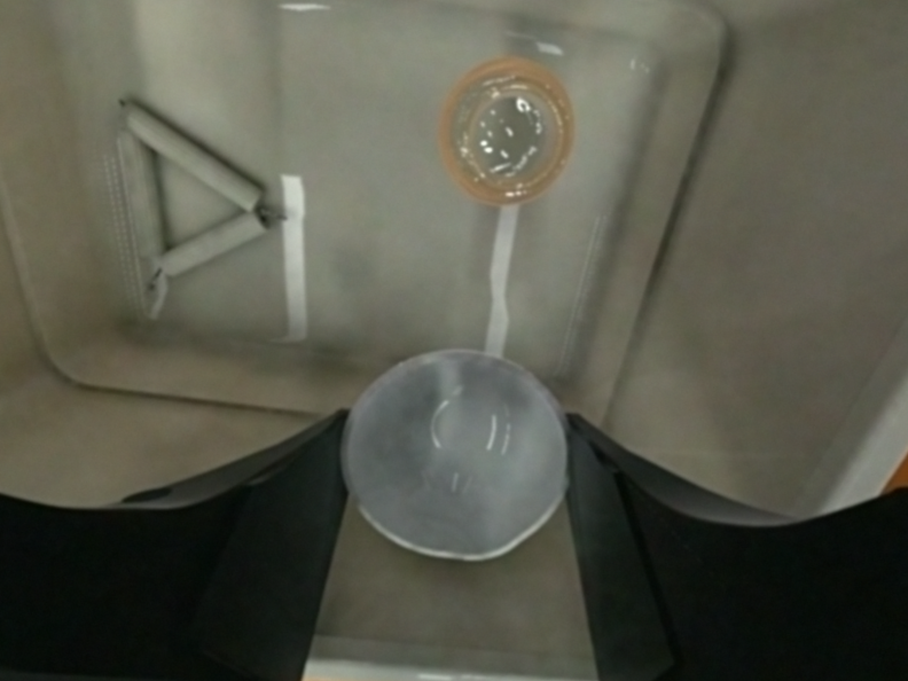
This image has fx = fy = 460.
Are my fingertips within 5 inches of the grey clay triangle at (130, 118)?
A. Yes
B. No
B
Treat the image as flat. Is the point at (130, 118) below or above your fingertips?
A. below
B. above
B
